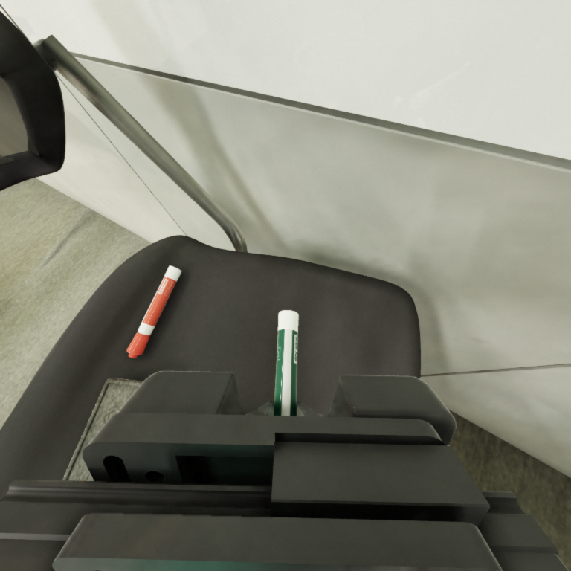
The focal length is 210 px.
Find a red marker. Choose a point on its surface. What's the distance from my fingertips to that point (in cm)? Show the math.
Where the fingertips would meet: pixel (284, 406), depth ≈ 14.6 cm
Red marker: pixel (159, 303), depth ≈ 27.2 cm
Ahead = object depth - fingertip depth = 27.2 - 14.6 = 12.6 cm
Right of the fingertips ≈ -16.1 cm
Down from the fingertips ≈ -6.0 cm
Straight-line distance = sqrt(ahead^2 + right^2 + down^2) = sqrt(12.6^2 + (-16.1)^2 + (-6.0)^2) = 21.3 cm
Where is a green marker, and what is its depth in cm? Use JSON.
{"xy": [282, 406], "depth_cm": 13.8}
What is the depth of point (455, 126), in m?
0.16
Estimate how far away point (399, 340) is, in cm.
24.1
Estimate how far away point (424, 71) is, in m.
0.14
